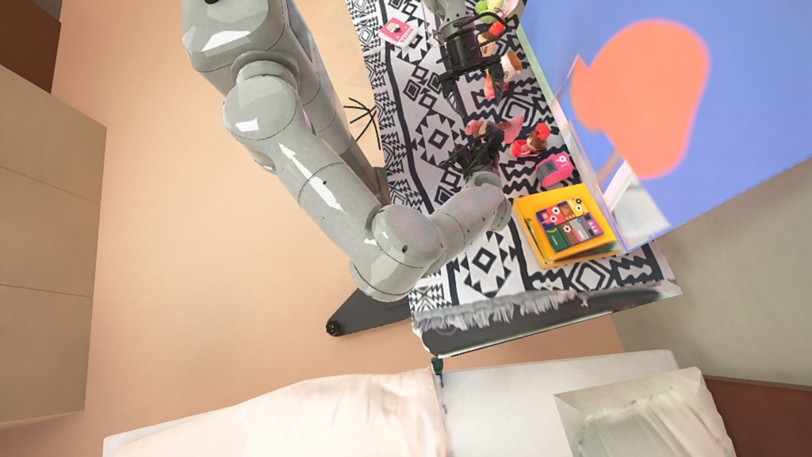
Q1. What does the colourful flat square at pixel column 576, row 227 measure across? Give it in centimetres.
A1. Approx. 11.6 centimeters.

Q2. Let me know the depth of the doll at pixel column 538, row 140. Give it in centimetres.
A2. Approx. 97.0 centimeters.

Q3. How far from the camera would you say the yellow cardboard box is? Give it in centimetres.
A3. Approx. 93.6 centimeters.

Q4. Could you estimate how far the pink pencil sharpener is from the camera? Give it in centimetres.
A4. Approx. 95.5 centimeters.

